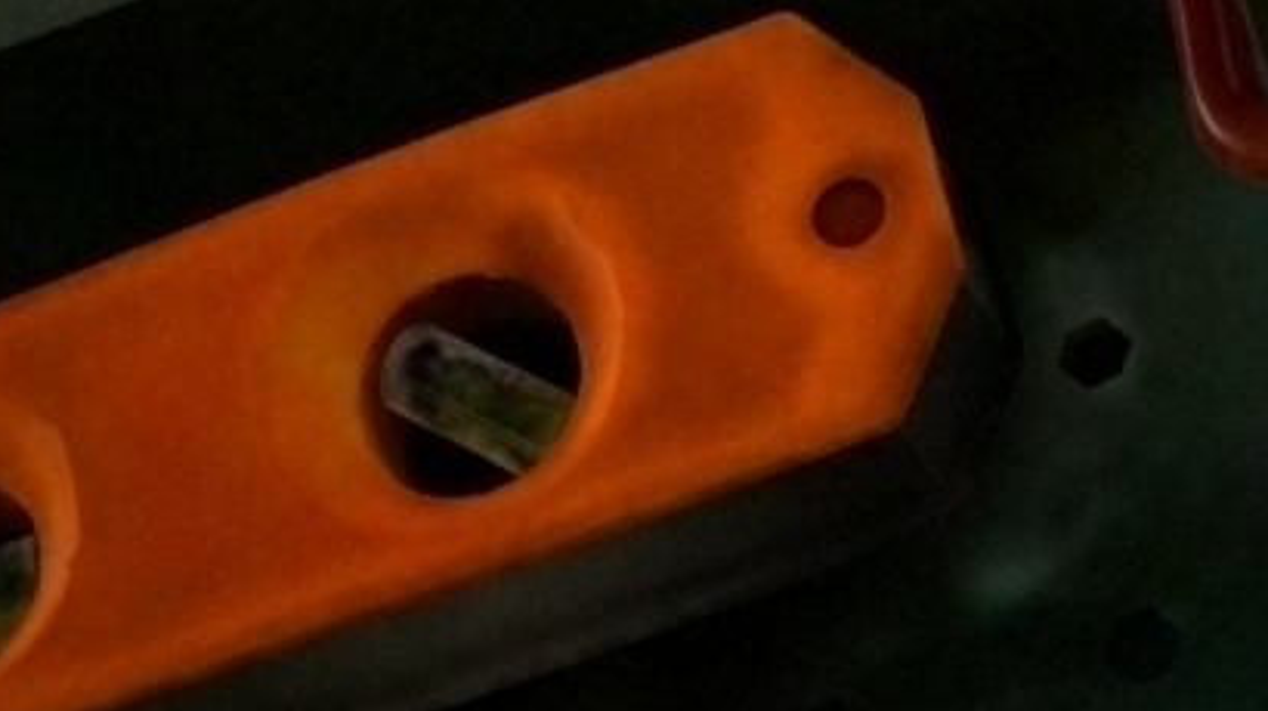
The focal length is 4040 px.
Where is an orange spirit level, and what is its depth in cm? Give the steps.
Location: (202, 459)
Edges: (275, 194), (458, 704)
Size in pixels = √((458 - 275)² + (704 - 194)²) = 542 px
Actual size ≈ 4.3 cm
Depth = focal length × actual size / size in pixels = 4040 × 4.3 / 542 = 32.1 cm
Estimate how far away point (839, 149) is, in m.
0.31
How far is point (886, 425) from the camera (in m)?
0.30
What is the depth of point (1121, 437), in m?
0.31
